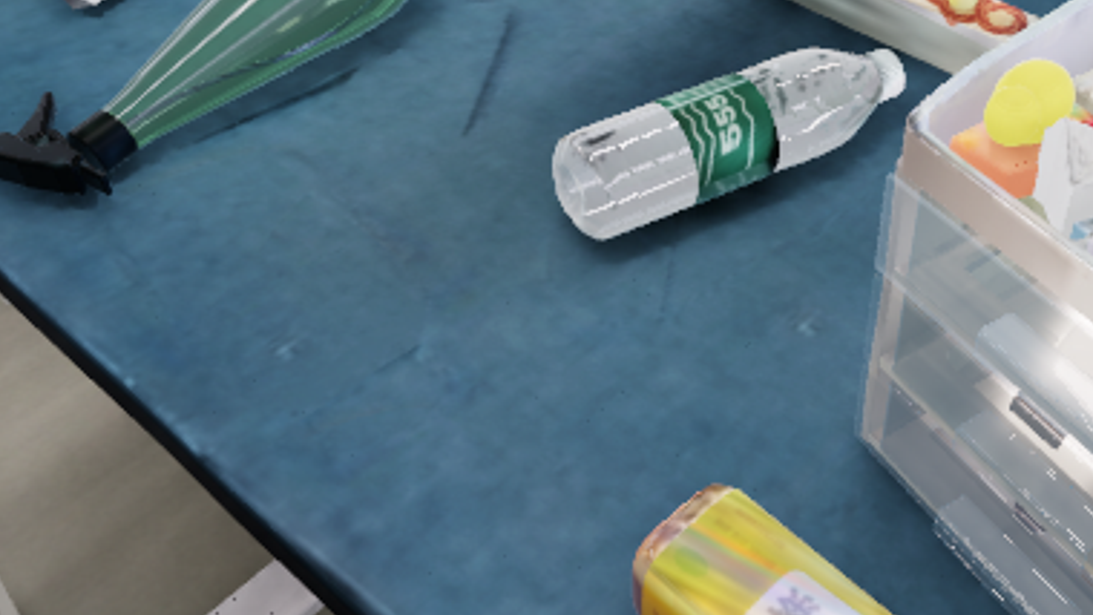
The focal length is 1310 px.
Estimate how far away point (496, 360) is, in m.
0.654
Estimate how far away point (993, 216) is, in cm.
47.2
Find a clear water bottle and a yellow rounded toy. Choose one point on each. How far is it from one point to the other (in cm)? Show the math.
Clear water bottle: pixel (619, 173), depth ≈ 68.8 cm
Yellow rounded toy: pixel (1016, 122), depth ≈ 47.2 cm
Offset across the image ≈ 16.5 cm
Depth offset = 68.8 - 47.2 = 21.6 cm
Distance = √(offset across the image² + depth offset²) = √(16.5² + 21.6²) = 27.2 cm
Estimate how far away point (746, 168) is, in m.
0.729
